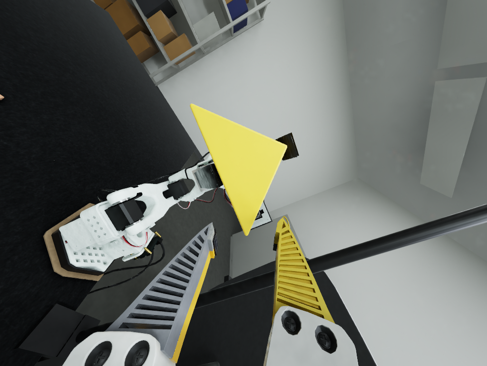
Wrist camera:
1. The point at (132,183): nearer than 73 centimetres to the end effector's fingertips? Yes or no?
yes
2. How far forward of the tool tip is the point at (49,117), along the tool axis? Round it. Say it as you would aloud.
twenty-three centimetres
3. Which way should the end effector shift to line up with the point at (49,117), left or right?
left
